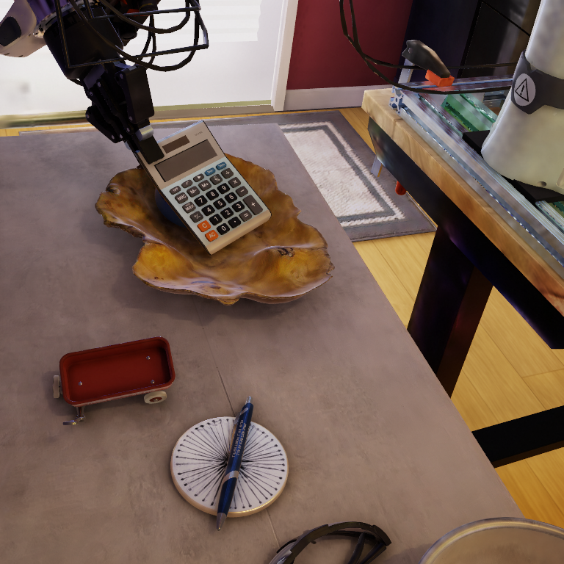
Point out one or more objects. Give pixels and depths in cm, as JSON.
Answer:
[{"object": "blue pen", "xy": [236, 444], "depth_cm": 68.8}, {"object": "black sunglasses", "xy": [287, 549], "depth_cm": 59.8}, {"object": "calculator", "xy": [216, 186], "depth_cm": 90.3}, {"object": "red toy wagon", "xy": [111, 380], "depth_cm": 71.7}]

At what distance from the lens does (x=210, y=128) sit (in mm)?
1151

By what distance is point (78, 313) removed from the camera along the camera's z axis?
0.818 m

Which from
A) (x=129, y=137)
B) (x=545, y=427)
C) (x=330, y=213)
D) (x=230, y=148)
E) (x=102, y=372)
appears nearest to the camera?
(x=102, y=372)

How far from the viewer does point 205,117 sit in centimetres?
273.1

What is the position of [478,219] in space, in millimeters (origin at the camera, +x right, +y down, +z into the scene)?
(264, -83, 1043)

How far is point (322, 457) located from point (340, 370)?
11.5cm

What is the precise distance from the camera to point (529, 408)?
72.55 inches

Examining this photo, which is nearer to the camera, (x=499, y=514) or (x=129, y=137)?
(x=499, y=514)

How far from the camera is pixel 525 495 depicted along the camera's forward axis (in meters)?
1.646

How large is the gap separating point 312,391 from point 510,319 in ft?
4.718

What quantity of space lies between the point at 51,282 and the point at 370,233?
5.089ft

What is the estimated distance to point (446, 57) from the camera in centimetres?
261.2

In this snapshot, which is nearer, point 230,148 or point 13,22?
point 13,22

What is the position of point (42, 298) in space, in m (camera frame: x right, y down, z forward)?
(-0.255, 0.018, 0.828)

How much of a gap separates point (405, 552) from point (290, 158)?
2.048ft

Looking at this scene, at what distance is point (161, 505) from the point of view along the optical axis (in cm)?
65.3

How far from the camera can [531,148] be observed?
38.98 inches
